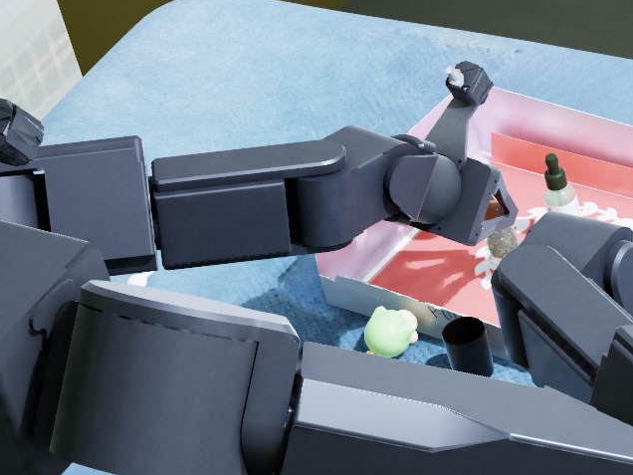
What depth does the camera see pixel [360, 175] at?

7.9ft

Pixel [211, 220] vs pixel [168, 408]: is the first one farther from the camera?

yes

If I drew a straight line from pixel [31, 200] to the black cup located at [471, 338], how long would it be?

1.3ft

